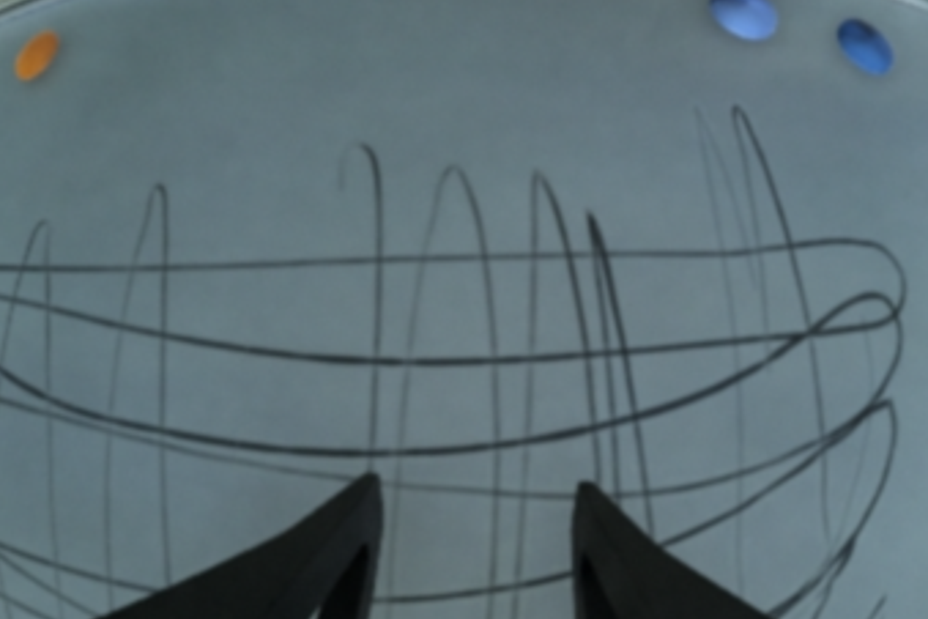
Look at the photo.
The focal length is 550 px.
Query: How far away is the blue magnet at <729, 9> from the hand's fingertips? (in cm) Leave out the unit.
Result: 18.7
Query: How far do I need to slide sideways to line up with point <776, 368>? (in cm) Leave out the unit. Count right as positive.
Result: 8.5
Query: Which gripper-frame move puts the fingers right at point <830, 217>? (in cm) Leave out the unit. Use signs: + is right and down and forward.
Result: (11.4, -4.7, 7.2)
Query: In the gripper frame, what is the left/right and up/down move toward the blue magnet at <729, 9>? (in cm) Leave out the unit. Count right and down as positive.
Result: (8.9, -11.7)
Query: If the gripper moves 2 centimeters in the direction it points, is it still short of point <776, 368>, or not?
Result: Yes
